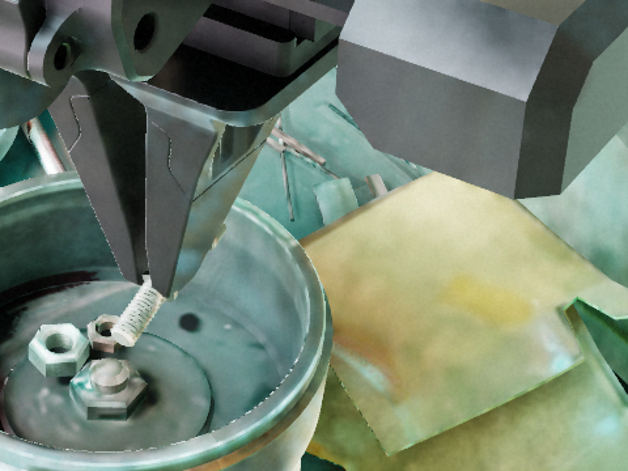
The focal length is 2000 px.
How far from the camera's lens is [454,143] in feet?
1.040

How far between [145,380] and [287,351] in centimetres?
3.3

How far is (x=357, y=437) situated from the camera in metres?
0.505

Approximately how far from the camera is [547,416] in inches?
19.26

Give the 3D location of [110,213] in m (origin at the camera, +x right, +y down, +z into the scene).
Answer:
(-0.041, -0.004, 0.400)

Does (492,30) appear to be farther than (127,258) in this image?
No

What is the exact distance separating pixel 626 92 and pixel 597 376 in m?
0.171

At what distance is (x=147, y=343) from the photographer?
47.0cm

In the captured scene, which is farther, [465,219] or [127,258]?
[465,219]

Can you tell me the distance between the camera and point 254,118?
34.4cm

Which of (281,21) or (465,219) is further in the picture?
(465,219)

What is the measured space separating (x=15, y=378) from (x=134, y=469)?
65mm

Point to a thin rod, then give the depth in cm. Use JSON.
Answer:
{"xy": [314, 155], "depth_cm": 58.9}

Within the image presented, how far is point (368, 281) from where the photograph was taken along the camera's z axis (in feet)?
1.658

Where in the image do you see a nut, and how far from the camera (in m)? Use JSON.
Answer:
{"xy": [43, 355], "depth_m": 0.456}

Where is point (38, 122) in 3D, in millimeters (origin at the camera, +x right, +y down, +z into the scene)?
(-81, -33, 587)

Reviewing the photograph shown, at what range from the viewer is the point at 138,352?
467 mm

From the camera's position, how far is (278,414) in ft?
1.370

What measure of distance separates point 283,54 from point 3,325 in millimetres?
151

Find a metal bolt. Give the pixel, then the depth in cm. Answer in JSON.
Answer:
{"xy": [143, 306], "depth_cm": 40.7}
